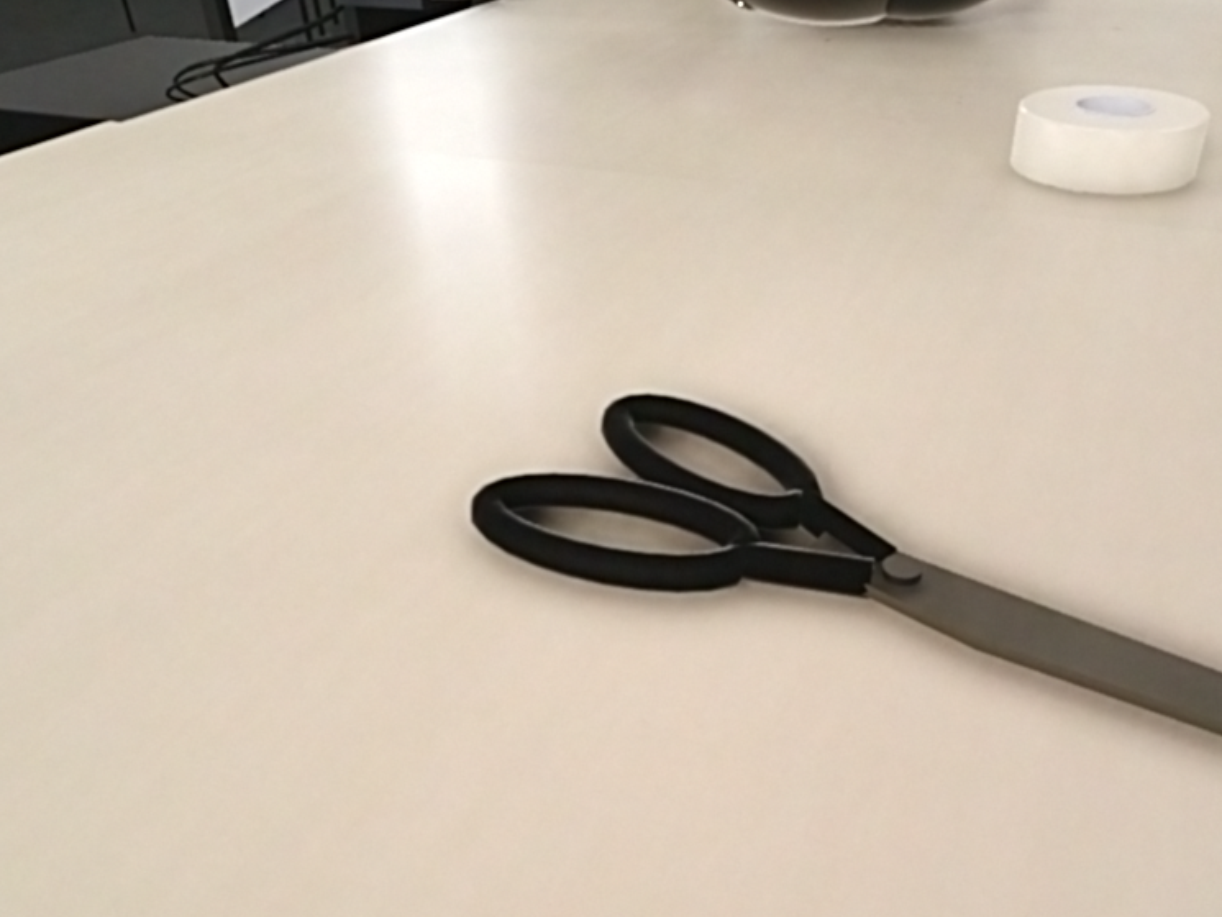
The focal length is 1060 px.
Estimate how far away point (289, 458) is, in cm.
27.0
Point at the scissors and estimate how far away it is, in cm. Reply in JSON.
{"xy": [901, 586], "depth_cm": 21.1}
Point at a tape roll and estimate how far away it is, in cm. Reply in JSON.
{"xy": [1081, 120], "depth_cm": 42.2}
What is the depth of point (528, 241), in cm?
39.1
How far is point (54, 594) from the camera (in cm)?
22.6
